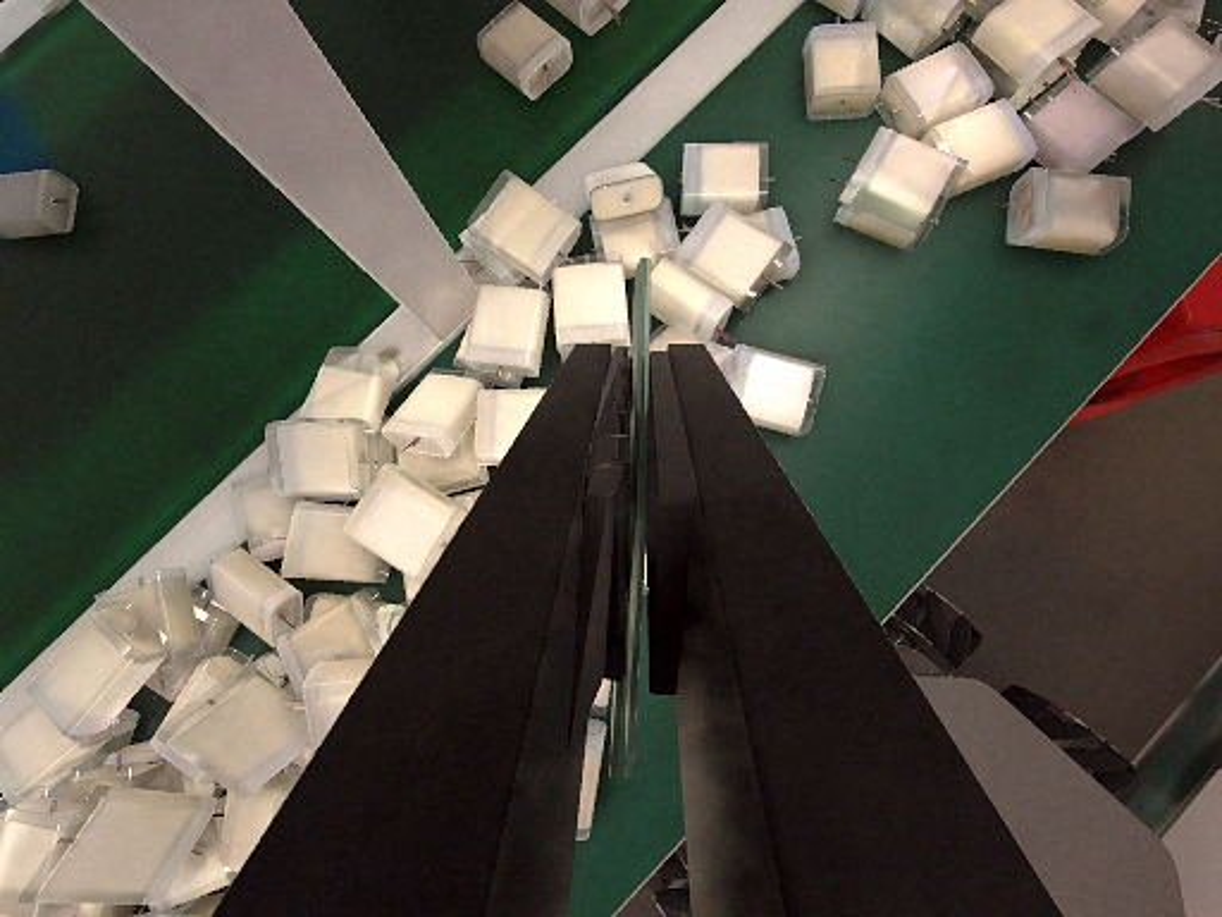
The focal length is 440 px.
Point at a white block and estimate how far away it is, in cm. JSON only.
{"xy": [502, 306], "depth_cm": 24.8}
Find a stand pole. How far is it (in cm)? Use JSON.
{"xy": [285, 75], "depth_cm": 13.3}
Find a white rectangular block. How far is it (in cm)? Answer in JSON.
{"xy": [103, 837], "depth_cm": 20.5}
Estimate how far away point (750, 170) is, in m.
0.27
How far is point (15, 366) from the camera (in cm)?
31.0
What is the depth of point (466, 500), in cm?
23.8
